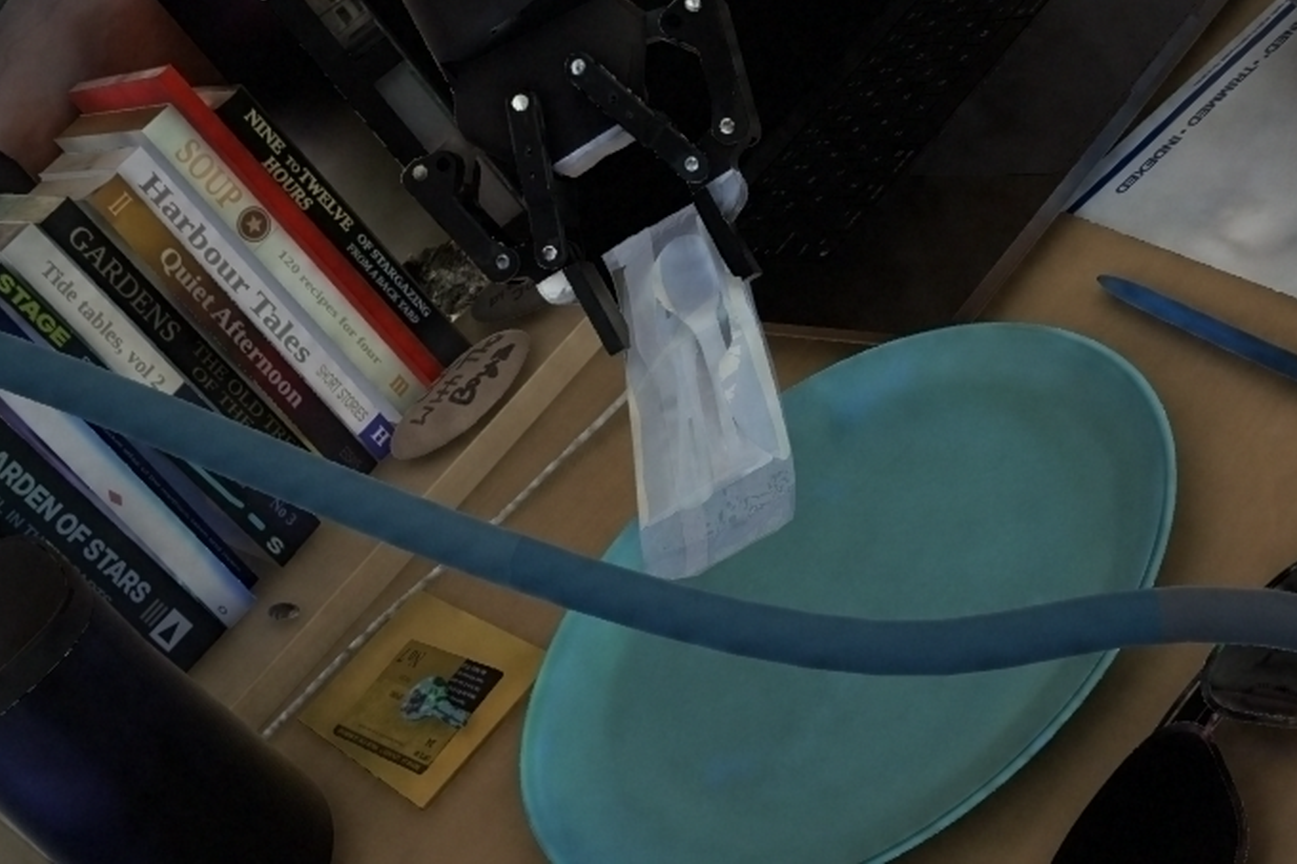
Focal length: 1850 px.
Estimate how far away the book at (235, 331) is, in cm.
91.8
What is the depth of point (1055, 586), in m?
0.607
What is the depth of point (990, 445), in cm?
68.7
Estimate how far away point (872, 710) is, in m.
0.615
